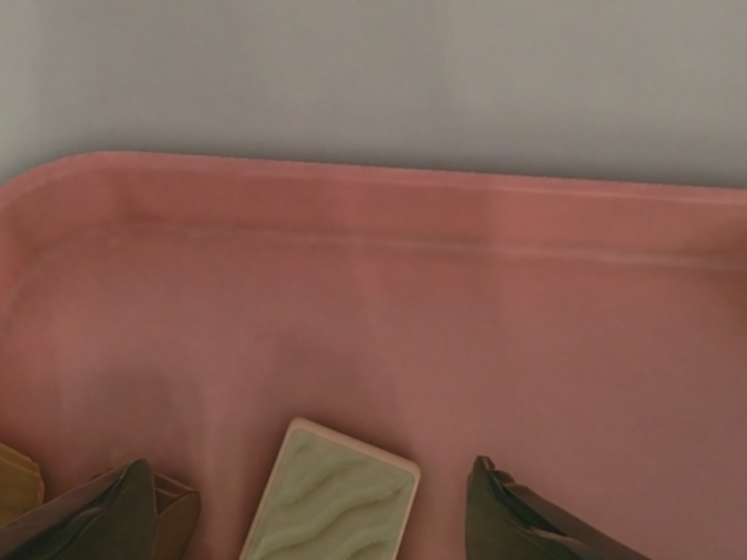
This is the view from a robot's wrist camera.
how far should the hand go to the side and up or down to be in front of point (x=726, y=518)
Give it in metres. Right by 0.072 m / down by 0.037 m.
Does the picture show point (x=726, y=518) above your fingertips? No.
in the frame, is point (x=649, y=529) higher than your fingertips No.
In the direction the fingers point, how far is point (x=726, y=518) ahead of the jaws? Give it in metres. About 0.013 m.
